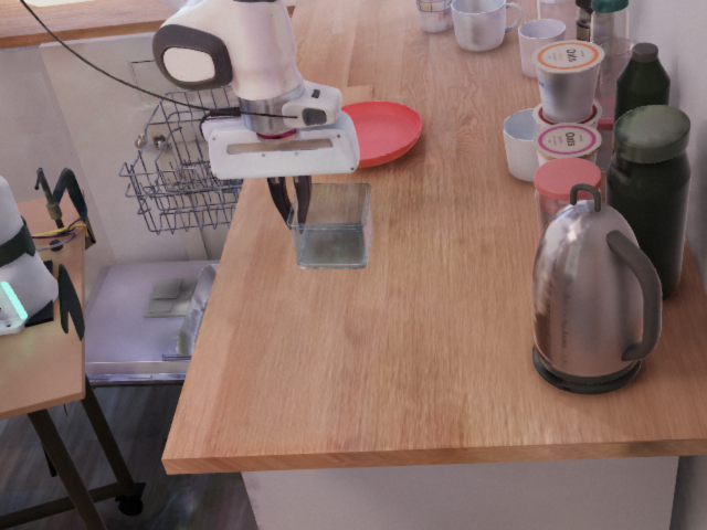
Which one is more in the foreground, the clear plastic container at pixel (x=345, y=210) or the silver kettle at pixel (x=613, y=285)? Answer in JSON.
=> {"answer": "silver kettle"}
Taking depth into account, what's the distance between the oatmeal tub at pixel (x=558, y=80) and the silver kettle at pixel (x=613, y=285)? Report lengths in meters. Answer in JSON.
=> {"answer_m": 0.34}
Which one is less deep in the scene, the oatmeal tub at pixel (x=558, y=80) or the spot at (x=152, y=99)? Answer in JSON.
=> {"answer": "oatmeal tub at pixel (x=558, y=80)"}
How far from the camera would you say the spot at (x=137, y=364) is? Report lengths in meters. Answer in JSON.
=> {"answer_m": 2.19}
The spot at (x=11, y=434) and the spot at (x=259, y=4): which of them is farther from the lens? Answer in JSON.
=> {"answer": "spot at (x=11, y=434)"}
